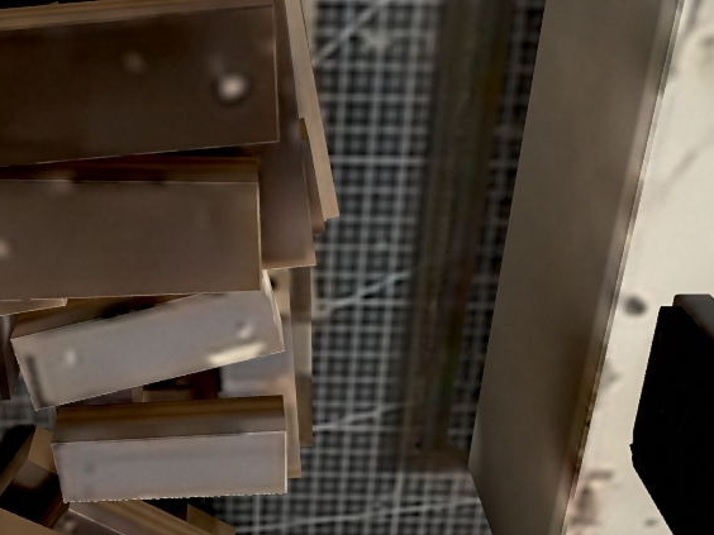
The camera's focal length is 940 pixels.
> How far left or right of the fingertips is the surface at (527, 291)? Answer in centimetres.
Roughly 8.5 centimetres right for the surface at (527, 291).
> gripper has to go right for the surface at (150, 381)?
No
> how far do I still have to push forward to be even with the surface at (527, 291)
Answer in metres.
0.145 metres ahead.
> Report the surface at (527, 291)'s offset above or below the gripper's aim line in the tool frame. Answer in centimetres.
It's 7.1 centimetres down.
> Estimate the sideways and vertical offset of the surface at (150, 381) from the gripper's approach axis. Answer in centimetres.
Move the gripper 1.9 centimetres left and 6.7 centimetres down.
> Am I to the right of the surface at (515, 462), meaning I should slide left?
No
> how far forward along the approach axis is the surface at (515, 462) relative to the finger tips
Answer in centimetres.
The surface at (515, 462) is 13.1 centimetres ahead.
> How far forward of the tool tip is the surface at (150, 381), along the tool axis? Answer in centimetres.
9.6 centimetres forward.
